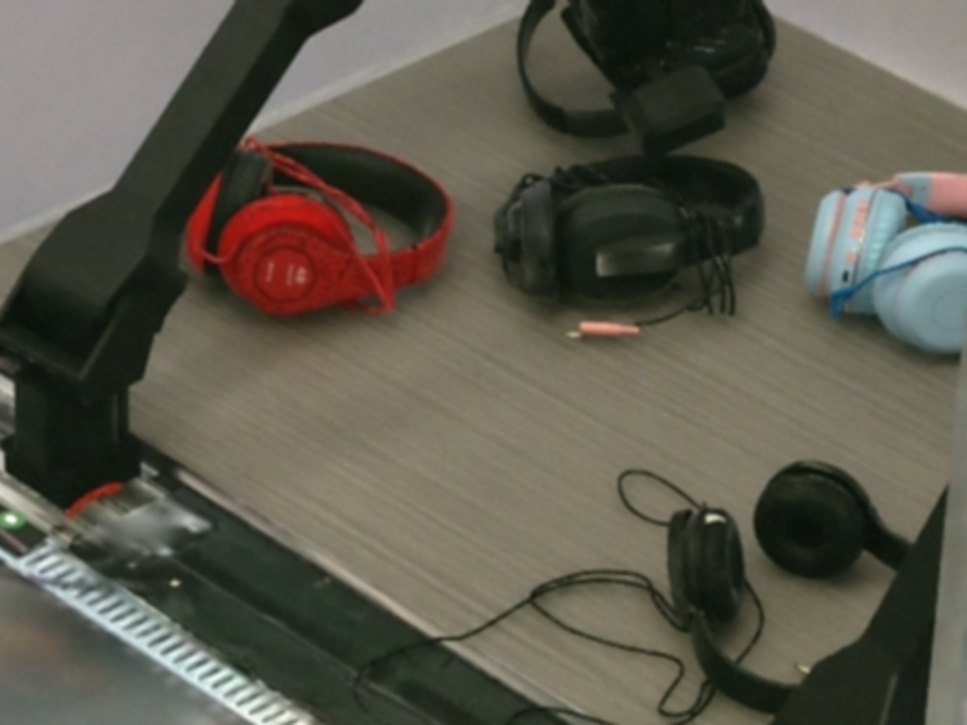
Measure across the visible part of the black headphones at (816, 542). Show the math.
Actual span ≈ 6.9 cm
Edge pixels: (786, 572), (866, 493)
Span in the image = √((866 − 786)² + (572 − 493)²) = 112 px
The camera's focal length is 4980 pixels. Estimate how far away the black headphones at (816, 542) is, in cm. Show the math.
Depth = focal length × actual span ÷ span in the image = 4980 × 6.9 ÷ 112 = 306.8 cm
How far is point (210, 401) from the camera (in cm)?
314.2
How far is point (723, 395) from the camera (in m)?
3.16
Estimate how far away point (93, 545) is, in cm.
299.8
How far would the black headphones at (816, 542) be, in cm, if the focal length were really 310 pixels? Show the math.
Depth = focal length × actual span ÷ span in the image = 310 × 6.9 ÷ 112 = 19.1 cm
